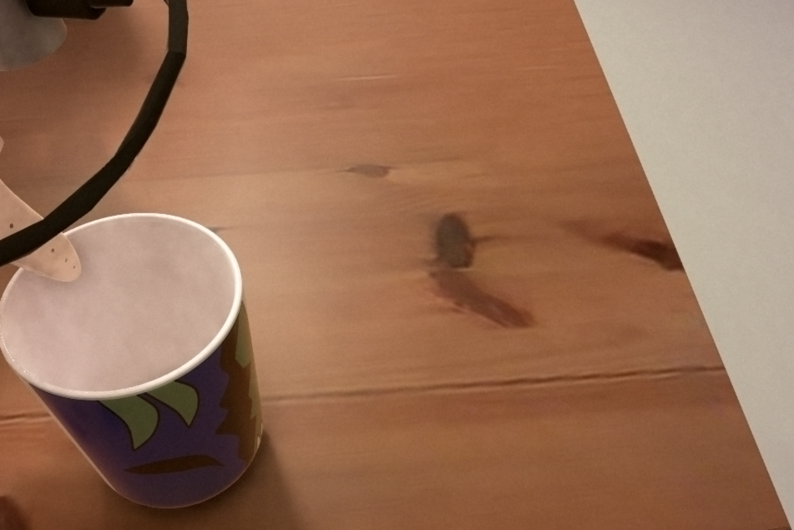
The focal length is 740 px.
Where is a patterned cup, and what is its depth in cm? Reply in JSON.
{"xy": [160, 282], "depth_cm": 29.9}
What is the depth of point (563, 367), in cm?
35.0
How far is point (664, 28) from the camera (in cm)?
180.2
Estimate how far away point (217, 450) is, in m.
0.278
